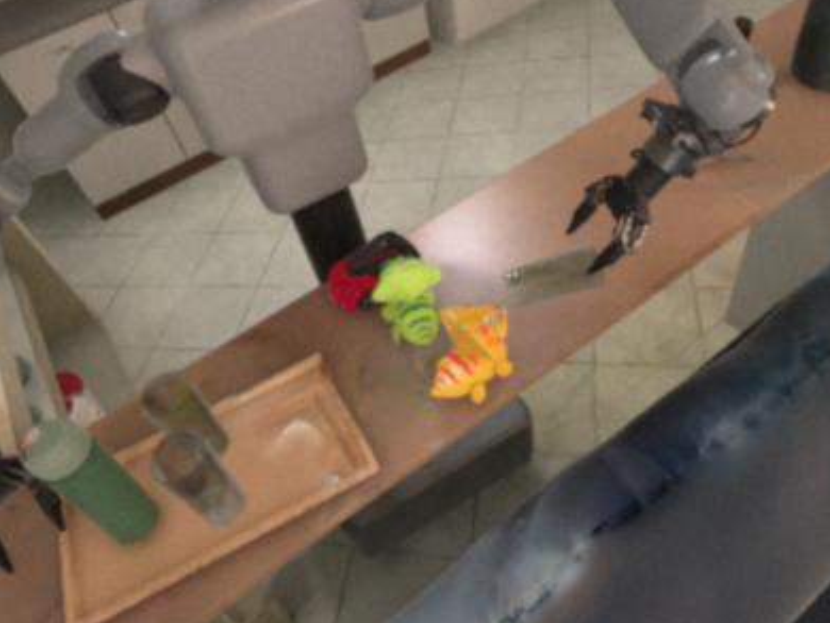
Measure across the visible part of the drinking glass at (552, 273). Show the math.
True size ≈ 6.5 cm
Opposite edges: (547, 257), (560, 297)
Apparent size = √((560 − 547)² + (297 − 257)²) = 42 px
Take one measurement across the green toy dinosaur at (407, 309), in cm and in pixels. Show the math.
True size ≈ 12.6 cm
Opposite edges: (407, 255), (407, 340)
Apparent size = 340 − 255 = 85 px
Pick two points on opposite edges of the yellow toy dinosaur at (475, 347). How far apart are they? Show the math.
True size ≈ 12.0 cm
Opposite edges: (469, 393), (481, 306)
Apparent size = √((481 − 469)² + (393 − 306)²) = 88 px
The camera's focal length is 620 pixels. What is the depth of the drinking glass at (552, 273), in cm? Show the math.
Distance from the camera = focal length × true size / apparent size = 620 × 6.5 / 42 = 96.0 cm
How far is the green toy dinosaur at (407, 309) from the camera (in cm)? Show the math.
Distance from the camera = focal length × true size / apparent size = 620 × 12.6 / 85 = 91.9 cm
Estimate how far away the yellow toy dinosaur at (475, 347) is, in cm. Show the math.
Distance from the camera = focal length × true size / apparent size = 620 × 12.0 / 88 = 84.5 cm
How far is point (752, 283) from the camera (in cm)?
181.1
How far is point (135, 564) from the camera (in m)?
0.802
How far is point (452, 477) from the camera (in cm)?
155.9
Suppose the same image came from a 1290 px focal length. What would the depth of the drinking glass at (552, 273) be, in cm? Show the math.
Distance from the camera = focal length × true size / apparent size = 1290 × 6.5 / 42 = 199.6 cm
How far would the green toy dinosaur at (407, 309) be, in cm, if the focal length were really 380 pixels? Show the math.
Distance from the camera = focal length × true size / apparent size = 380 × 12.6 / 85 = 56.3 cm
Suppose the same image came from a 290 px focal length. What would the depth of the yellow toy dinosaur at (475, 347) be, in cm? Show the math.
Distance from the camera = focal length × true size / apparent size = 290 × 12.0 / 88 = 39.5 cm
